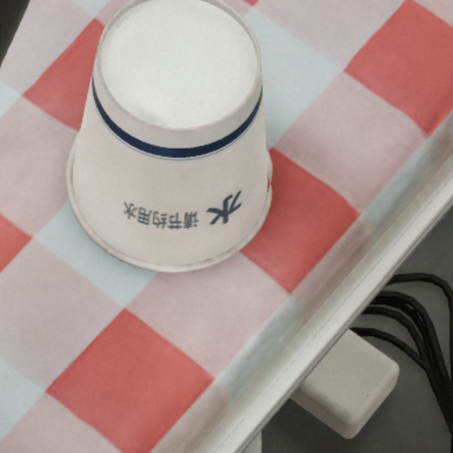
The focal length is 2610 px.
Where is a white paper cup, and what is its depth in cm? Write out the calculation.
Pixel: (188, 57)
Opposite edges: (79, 130), (264, 130)
Span in pixels = 264 - 79 = 185 px
Real span ≈ 6.3 cm
Distance from the camera = focal length × real span / span in pixels = 2610 × 6.3 / 185 = 88.9 cm
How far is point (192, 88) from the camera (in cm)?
83.5
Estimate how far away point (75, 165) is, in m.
0.892
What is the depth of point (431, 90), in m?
0.937
